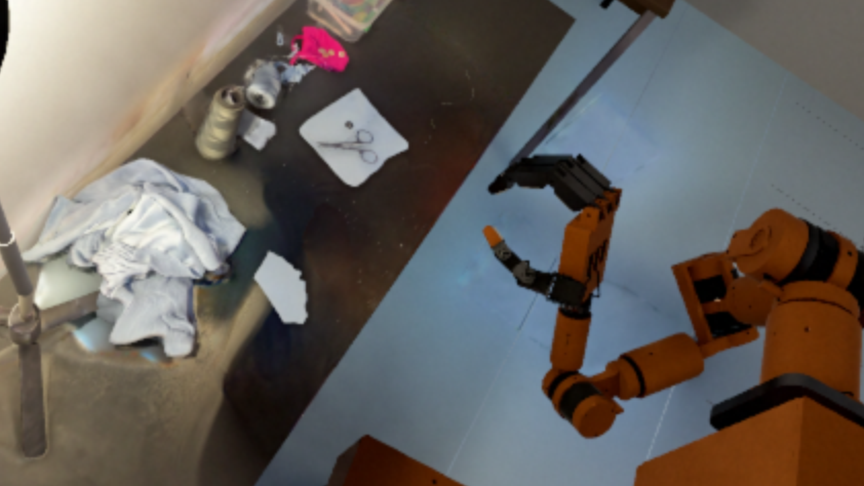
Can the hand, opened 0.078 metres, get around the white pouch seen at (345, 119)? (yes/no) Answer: no
